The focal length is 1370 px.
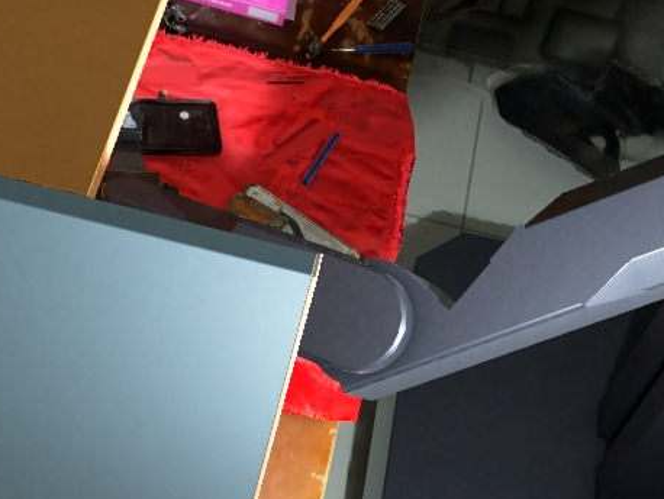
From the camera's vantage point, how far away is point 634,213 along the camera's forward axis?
98.2 cm

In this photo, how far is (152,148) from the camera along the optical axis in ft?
4.96

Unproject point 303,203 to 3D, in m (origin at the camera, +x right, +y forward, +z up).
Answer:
(-0.031, 1.503, 0.050)

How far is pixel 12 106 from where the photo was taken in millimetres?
724

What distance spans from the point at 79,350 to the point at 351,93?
87.4cm

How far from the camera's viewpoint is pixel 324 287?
3.417ft

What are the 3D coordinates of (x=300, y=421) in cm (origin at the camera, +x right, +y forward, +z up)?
(-3.1, 137.1, -17.1)

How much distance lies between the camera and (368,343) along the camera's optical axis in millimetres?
1019

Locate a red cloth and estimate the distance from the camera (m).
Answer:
(374, 206), 1.527 m

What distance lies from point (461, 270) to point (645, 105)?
0.61 metres

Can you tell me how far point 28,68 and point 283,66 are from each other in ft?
2.93

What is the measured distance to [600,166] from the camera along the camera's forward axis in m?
2.25

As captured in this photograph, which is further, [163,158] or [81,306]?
[163,158]

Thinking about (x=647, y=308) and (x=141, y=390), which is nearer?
(x=141, y=390)

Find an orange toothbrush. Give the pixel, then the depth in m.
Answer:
[350,7], 1.702 m

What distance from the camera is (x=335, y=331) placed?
103.1cm

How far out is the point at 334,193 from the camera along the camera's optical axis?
1.52 m

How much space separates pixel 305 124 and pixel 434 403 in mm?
419
